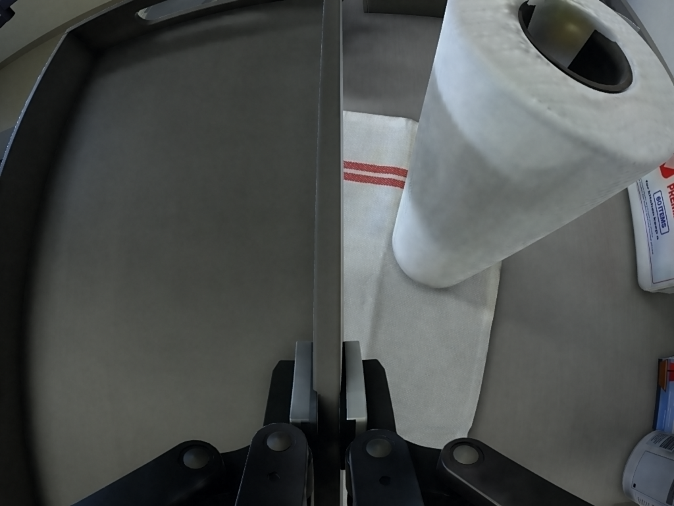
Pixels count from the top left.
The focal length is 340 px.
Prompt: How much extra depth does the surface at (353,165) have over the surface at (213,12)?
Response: 203 millimetres

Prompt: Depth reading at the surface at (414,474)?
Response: 54 millimetres

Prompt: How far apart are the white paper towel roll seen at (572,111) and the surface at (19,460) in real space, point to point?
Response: 298 millimetres

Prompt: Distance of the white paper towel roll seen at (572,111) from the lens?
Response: 66 millimetres

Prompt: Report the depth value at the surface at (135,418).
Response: 116 millimetres

